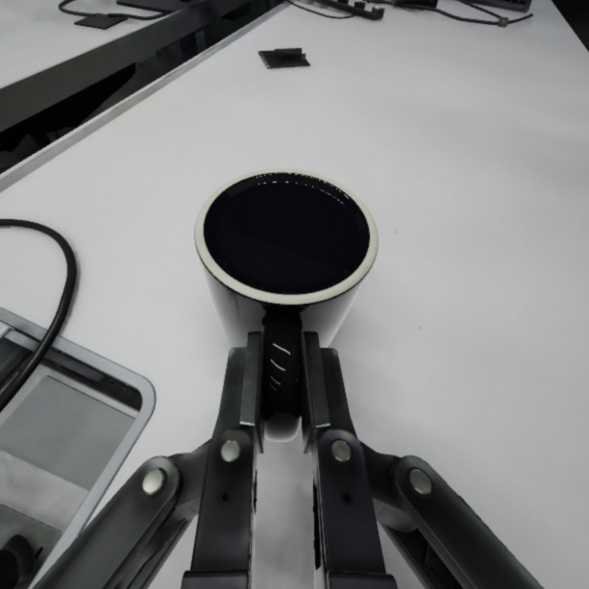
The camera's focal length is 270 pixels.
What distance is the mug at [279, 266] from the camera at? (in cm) 11.0 cm.
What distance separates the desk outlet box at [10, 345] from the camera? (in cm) 17.4 cm.
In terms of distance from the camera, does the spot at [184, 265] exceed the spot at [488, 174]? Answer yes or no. No.
